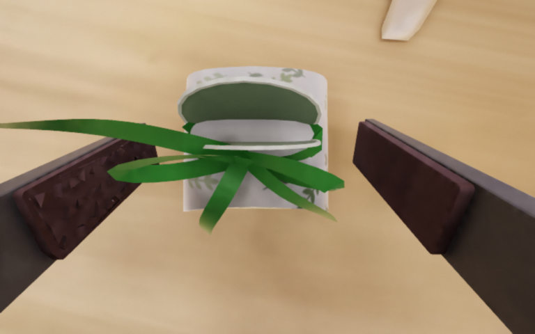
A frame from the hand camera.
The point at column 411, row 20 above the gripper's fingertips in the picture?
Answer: Yes.
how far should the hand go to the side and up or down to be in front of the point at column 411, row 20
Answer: Right 9.8 cm, up 5.7 cm.
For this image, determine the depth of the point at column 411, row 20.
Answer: 14.0 cm.
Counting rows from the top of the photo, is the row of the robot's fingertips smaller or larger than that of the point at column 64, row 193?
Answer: Smaller.
